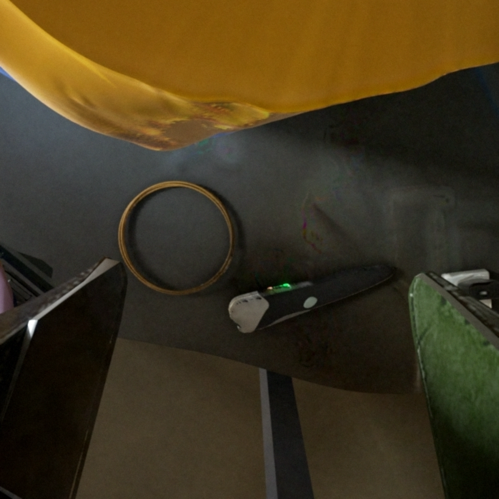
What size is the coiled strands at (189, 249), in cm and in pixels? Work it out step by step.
Actual span: about 12.2 cm
Endpoints: (136, 196), (218, 278)
Span in the image = sqrt((218 - 136)^2 + (278 - 196)^2) = 116 px
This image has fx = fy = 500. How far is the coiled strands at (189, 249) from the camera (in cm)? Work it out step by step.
Depth = focal length * actual span / span in the image = 500 * 12.2 / 116 = 52.6 cm
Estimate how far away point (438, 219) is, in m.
0.532
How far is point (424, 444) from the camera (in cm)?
114.2
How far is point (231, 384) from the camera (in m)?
1.102
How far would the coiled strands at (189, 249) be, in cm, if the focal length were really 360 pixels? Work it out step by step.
Depth = focal length * actual span / span in the image = 360 * 12.2 / 116 = 37.9 cm
